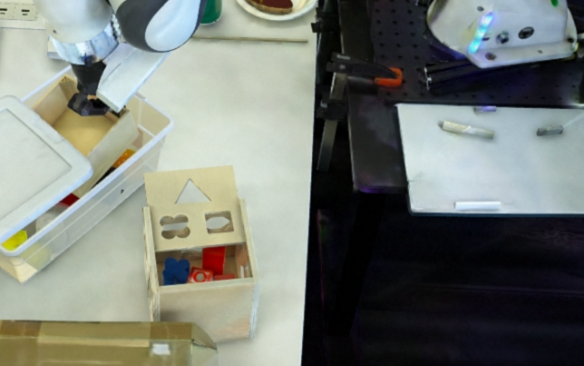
Question: In three-dimensional space, how far apart are the point at (345, 194) and the white bin lid seen at (14, 182)? Use meters.
Answer: 1.27

Question: So how far away from us is the point at (345, 194) in this picture? Use meters.
Answer: 2.58

Question: Depth reading at the wooden shape sorter box seen at (209, 311)? Use meters.
Answer: 1.37

Question: Could you estimate how far the white rectangular slab seen at (549, 175) is from the camera? Use meters.
Answer: 1.48

